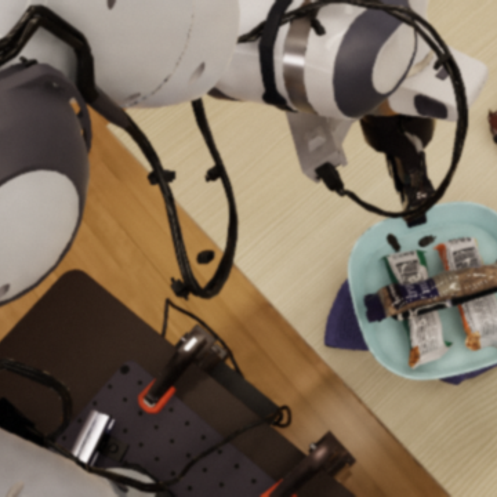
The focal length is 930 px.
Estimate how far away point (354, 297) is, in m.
0.96
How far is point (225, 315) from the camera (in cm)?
188.1
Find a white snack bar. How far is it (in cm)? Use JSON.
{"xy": [423, 347], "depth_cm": 93.7}
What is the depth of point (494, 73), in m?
1.20
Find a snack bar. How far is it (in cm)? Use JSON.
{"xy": [438, 297], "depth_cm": 92.1}
